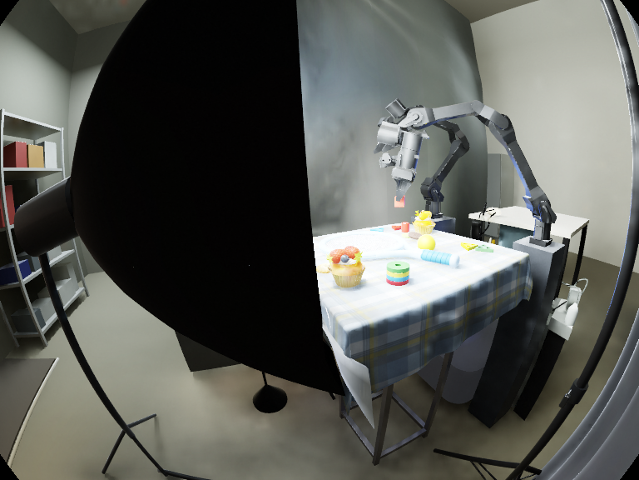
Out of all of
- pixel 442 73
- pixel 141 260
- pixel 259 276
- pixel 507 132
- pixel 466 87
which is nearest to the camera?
pixel 259 276

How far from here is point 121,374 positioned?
1.086 metres

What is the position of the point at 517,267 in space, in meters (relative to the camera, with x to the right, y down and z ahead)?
(0.474, 0.065, 0.511)

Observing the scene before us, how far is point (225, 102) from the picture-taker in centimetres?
21.6

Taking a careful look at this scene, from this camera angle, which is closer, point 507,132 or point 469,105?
point 507,132

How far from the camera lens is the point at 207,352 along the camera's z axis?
120.7 centimetres

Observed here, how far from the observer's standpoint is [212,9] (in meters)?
0.196

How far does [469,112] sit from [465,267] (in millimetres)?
439

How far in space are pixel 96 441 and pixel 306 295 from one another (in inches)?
52.65

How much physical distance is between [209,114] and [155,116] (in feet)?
0.249

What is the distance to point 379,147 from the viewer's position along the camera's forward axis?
1007 mm

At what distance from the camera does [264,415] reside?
95.1cm

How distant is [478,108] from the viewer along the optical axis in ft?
1.912

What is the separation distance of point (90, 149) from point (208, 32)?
242 mm

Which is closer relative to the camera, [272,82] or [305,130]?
[272,82]

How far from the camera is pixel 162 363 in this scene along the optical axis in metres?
1.239

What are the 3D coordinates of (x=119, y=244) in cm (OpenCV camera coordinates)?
(-26.1, 0.6, 27.7)
